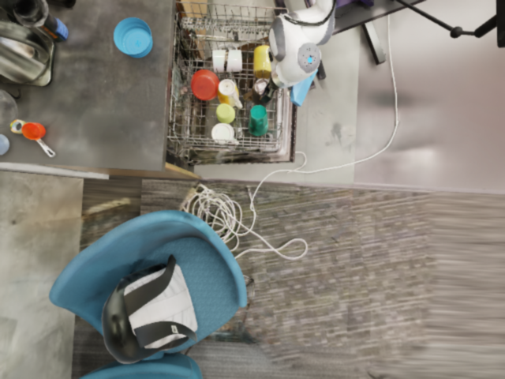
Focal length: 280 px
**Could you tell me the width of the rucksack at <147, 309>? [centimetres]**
I'd say 40.2 cm.

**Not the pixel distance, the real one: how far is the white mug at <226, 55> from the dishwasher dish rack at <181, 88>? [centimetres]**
Approximately 23.5 cm.

